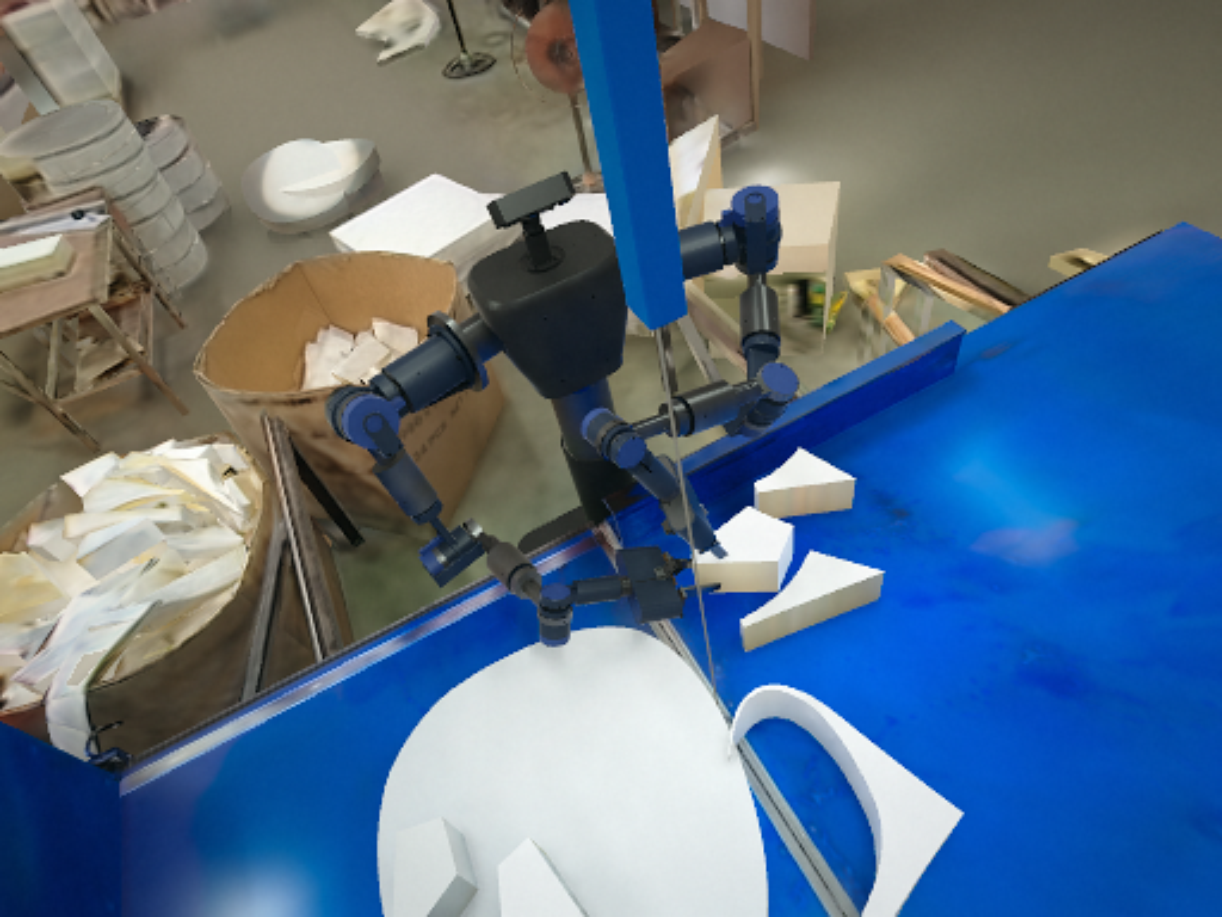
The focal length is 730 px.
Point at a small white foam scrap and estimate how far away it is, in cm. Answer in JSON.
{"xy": [437, 877], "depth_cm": 111.2}
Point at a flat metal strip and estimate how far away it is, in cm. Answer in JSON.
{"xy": [454, 612], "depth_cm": 168.3}
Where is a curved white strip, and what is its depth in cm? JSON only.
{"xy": [893, 825], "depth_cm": 115.3}
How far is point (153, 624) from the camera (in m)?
1.938
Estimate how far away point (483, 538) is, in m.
1.553
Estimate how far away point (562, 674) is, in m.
1.417
